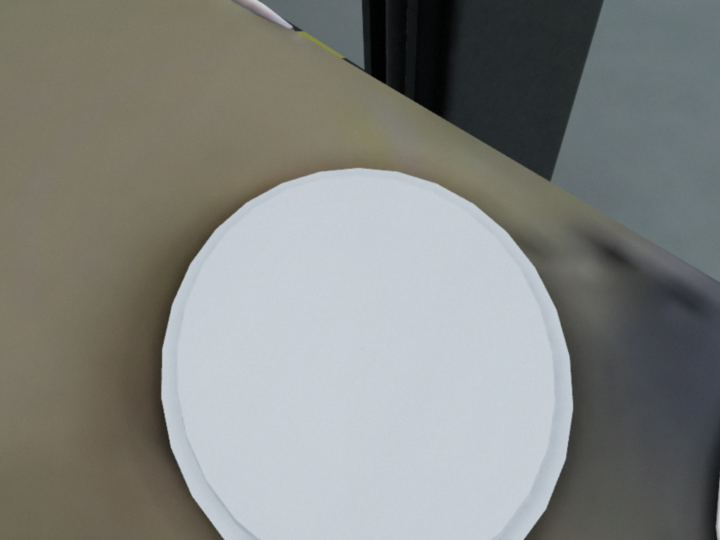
the disc near column 362, row 397 vs the surface at column 335, row 83 farther ... surface at column 335, row 83
viewer distance to the surface at column 516, row 461 (millimetres) ... 132
the surface at column 89, row 215 depth value (millimetres) ... 175
camera range to the surface at column 17, row 356 (millimetres) ... 158
camera-to-surface at column 622, row 162 distance (millimetres) ... 1102
the surface at column 335, row 83 ↔ the disc near column 362, row 397 distance (millimetres) ... 86
